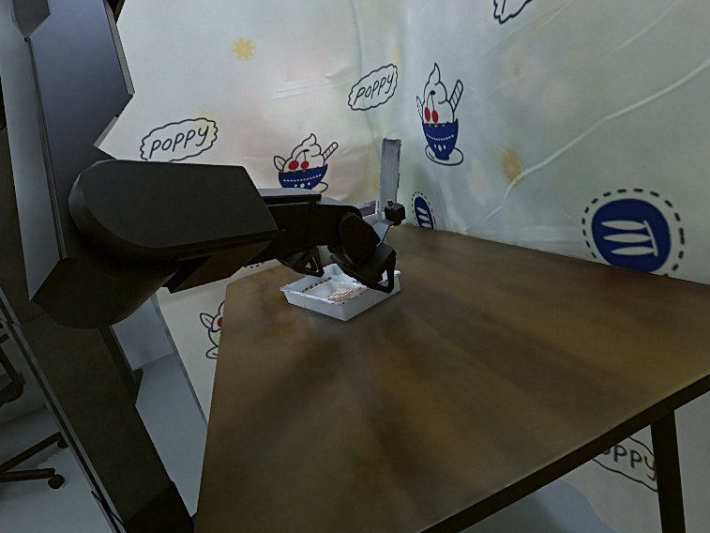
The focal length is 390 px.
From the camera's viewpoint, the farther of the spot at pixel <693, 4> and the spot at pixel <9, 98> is the spot at pixel <693, 4>.
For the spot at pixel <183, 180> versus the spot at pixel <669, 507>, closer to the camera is the spot at pixel <183, 180>.
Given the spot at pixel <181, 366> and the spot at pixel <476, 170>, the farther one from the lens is the spot at pixel <181, 366>.
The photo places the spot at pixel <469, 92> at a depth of 0.72m.
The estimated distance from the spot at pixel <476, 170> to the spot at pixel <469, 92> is 0.15m.
